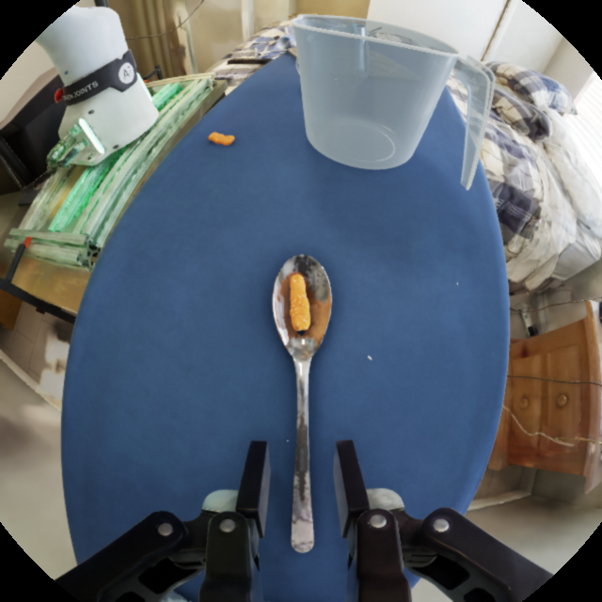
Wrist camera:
| farther from camera (the white pillow at column 566, row 184 vs the point at column 428, row 304) | The white pillow at column 566, row 184. |
| farther from camera (the silver spoon at column 302, row 363 vs the point at column 527, row 322) | The point at column 527, row 322. |
| farther from camera (the point at column 107, row 190 vs the translucent measuring cup at column 392, row 74) | The point at column 107, row 190. |
| farther from camera (the point at column 242, row 62 vs the point at column 99, row 233) | The point at column 242, row 62. |
| farther from camera (the point at column 420, row 294 vs the point at column 241, row 443) | The point at column 420, row 294. |
| distance the translucent measuring cup at column 392, row 74 to the silver spoon at column 302, row 363 | 6.9 inches. |
